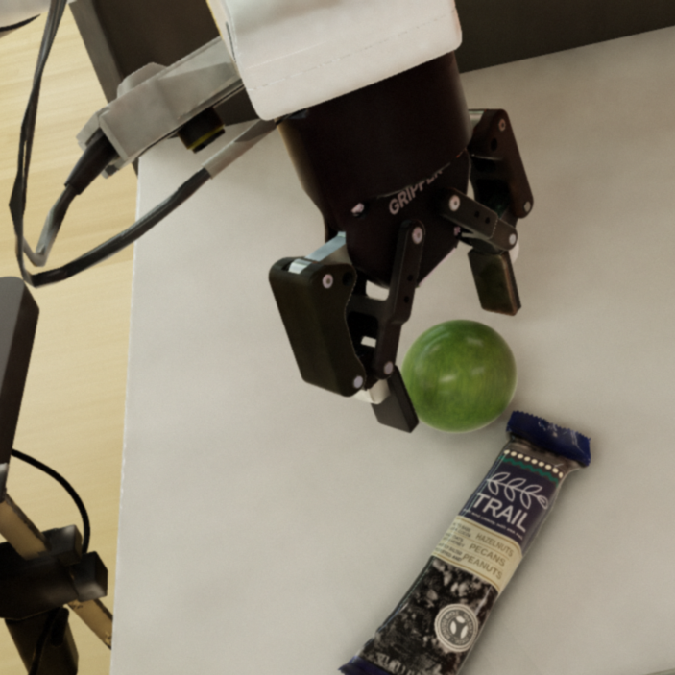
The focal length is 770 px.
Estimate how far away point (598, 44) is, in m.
0.678
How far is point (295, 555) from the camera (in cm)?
38.1
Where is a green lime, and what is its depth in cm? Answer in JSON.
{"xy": [440, 379], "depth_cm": 37.7}
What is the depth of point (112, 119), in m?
0.307
